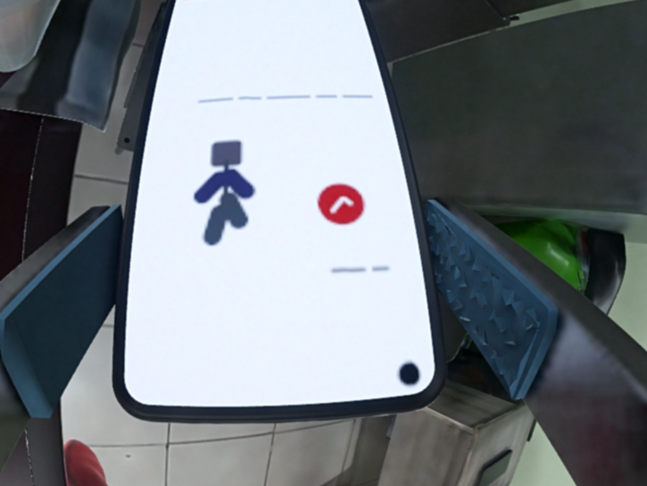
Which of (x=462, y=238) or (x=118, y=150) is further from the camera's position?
(x=118, y=150)

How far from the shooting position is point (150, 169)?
0.300ft

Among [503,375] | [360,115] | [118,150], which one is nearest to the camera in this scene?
[503,375]

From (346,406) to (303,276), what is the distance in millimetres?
30

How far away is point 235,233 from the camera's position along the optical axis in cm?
8.7

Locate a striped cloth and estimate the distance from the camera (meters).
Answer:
(121, 21), 0.168 meters

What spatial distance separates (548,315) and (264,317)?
55 millimetres

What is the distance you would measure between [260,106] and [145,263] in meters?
0.05

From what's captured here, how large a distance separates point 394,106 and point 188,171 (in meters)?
0.06

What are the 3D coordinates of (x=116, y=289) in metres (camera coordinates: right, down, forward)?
(-0.047, 0.011, 0.079)

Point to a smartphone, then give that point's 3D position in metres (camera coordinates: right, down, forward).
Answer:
(271, 288), at (-0.011, 0.010, 0.084)

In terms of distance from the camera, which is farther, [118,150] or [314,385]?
[118,150]

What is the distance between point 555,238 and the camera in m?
1.05

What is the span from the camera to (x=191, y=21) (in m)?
0.11

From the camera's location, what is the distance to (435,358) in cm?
8.1

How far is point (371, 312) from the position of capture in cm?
8.4

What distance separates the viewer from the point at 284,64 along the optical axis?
10.8 cm

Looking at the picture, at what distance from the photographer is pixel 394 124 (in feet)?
0.34

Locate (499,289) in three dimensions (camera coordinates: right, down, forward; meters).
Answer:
(0.031, 0.008, 0.064)
